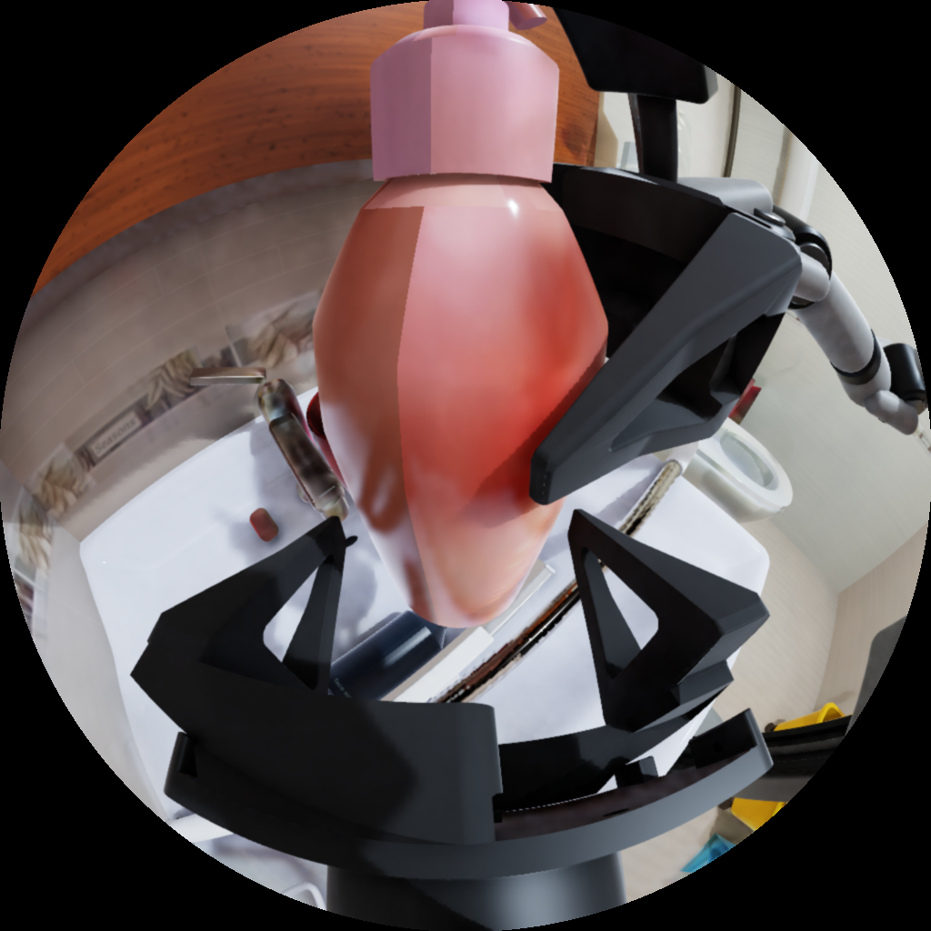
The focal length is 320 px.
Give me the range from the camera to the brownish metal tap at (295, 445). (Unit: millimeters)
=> ~207 mm
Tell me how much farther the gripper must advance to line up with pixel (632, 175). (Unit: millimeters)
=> ~9 mm
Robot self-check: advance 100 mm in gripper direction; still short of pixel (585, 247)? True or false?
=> false
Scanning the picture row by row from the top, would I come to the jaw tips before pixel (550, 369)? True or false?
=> false
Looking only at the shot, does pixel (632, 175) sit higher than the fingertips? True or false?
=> true
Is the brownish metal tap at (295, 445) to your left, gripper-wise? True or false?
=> true
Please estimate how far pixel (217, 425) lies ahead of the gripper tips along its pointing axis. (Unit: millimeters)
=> ~161 mm
